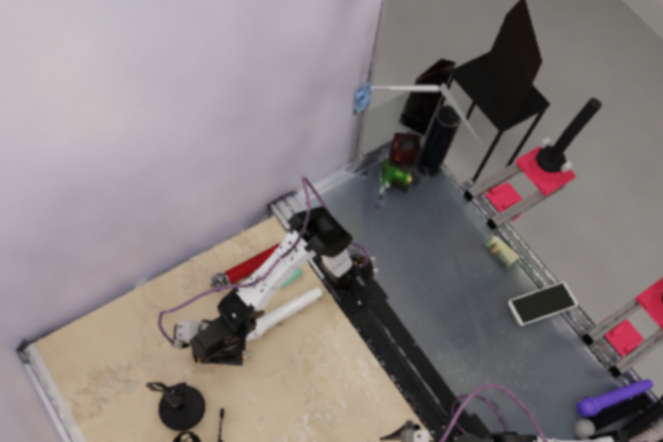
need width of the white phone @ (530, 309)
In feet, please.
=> 0.3 ft
